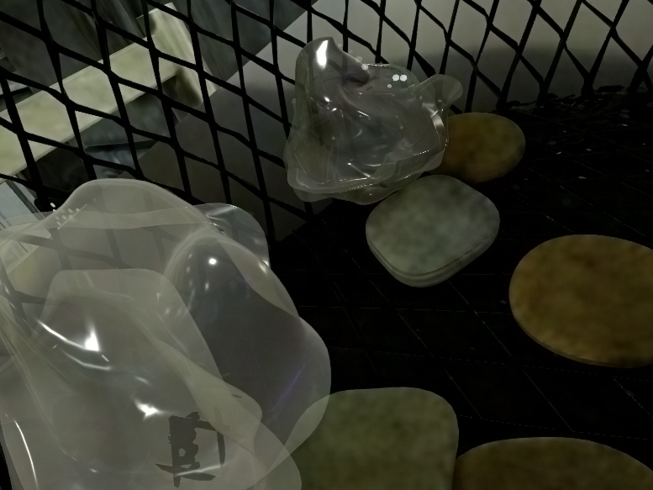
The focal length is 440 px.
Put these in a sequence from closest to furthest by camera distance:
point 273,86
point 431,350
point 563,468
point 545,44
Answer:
1. point 563,468
2. point 431,350
3. point 545,44
4. point 273,86

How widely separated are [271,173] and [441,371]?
0.10m

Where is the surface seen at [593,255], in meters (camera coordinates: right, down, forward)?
(0.043, 0.001, 0.072)

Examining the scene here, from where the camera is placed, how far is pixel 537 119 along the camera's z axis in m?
0.11

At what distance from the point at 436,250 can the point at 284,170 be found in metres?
0.08

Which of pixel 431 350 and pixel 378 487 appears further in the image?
pixel 431 350

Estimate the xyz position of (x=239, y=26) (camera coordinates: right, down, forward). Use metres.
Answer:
(-0.140, -0.354, 0.672)

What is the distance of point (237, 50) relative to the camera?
96 millimetres

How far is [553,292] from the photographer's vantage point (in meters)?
0.07

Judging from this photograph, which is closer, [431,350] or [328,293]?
[431,350]

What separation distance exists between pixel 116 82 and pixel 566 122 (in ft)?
0.34

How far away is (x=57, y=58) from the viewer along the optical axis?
0.08 meters

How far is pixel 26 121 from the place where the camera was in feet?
1.16

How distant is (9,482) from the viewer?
0.219ft

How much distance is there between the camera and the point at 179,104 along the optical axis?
0.299ft

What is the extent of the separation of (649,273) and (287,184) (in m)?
0.10

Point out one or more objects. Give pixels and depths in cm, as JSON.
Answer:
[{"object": "green rounded-square slab", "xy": [407, 437], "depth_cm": 5.8}, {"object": "empty wrapper", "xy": [192, 398], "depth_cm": 3.9}, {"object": "orange-brown disc", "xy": [593, 303], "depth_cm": 6.7}, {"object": "pale rounded-square slab", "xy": [437, 242], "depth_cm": 8.1}]

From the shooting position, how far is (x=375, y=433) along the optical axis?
0.06m
